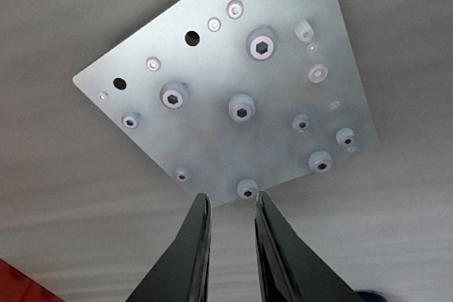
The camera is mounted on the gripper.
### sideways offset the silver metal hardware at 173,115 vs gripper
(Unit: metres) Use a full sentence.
With respect to the gripper tips, the lateral displacement of the silver metal hardware at 173,115 is 0.029 m left.

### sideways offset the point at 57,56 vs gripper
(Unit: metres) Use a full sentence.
With respect to the gripper tips, the lateral displacement of the point at 57,56 is 0.101 m left.

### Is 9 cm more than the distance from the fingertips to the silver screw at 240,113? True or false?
True.

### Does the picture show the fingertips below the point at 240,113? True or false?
True.

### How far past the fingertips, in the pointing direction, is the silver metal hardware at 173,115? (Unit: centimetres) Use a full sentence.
Along the tool axis, the silver metal hardware at 173,115 sits beyond the tool tip by 3.6 cm.

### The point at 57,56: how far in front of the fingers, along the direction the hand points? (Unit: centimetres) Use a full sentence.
Projected onto the approach axis, the distance from the fingertips to the point at 57,56 comes to 7.7 cm.

